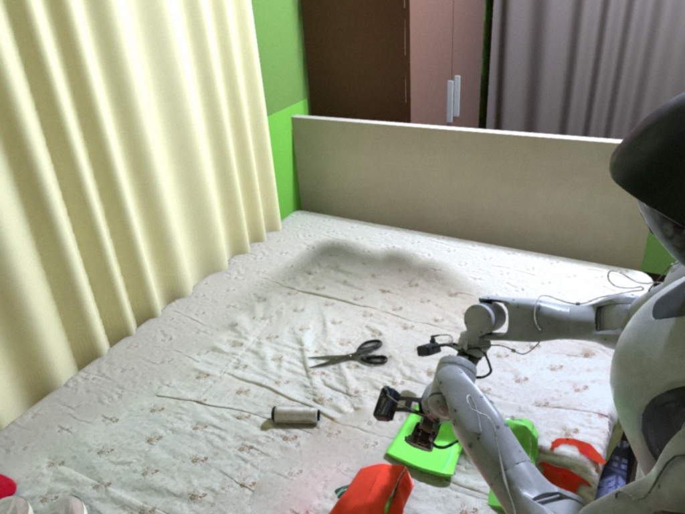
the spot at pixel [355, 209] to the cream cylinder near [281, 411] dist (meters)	1.27
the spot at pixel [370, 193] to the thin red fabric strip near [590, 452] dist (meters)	1.43
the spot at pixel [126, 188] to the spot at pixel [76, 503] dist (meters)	0.90
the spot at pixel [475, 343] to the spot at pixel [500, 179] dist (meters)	0.96
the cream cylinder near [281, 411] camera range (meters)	1.47
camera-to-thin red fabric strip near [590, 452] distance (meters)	1.35
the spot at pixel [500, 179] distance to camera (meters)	2.18
